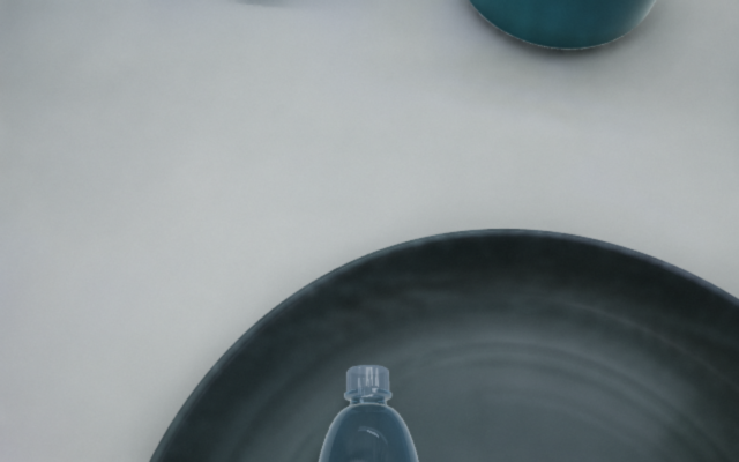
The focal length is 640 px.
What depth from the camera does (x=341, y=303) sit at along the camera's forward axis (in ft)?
0.764

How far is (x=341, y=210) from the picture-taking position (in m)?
0.275

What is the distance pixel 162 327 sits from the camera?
0.819ft

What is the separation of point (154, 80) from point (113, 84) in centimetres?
1.9

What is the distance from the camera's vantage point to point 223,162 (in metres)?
0.285

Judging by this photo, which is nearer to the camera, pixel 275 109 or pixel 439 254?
pixel 439 254

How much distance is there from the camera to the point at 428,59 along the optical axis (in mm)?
315

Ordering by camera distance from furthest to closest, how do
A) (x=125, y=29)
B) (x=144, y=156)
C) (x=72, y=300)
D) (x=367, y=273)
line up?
1. (x=125, y=29)
2. (x=144, y=156)
3. (x=72, y=300)
4. (x=367, y=273)

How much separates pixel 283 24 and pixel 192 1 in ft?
0.164

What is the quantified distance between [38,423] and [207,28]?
197mm

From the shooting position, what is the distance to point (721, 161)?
29.2 centimetres

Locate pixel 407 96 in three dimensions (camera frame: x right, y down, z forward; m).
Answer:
(0.018, -0.064, 0.305)

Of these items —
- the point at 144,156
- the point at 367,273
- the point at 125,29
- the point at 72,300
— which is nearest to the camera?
the point at 367,273

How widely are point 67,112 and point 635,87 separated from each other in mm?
270

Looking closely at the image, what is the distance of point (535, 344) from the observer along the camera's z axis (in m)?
0.242

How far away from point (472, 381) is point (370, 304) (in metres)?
0.047

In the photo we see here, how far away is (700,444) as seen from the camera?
228mm

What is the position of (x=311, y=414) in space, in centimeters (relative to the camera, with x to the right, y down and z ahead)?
(-2.1, 6.6, 22.8)

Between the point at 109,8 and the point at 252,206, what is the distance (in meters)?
0.141

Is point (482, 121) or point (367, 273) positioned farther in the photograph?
point (482, 121)

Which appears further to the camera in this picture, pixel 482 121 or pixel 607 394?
pixel 482 121

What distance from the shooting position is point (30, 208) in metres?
0.272

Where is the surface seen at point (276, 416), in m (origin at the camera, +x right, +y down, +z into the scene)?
(-0.033, 0.066, 0.226)
